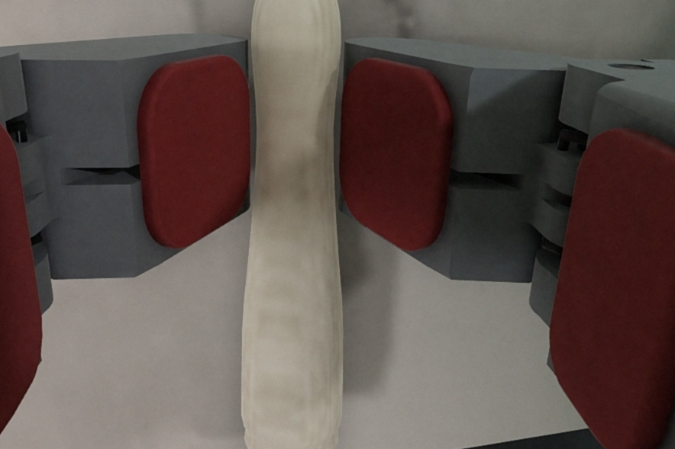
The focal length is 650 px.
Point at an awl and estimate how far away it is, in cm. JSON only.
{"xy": [302, 88], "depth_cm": 11.9}
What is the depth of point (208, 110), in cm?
11.0
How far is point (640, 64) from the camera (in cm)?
9.0
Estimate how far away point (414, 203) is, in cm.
10.7
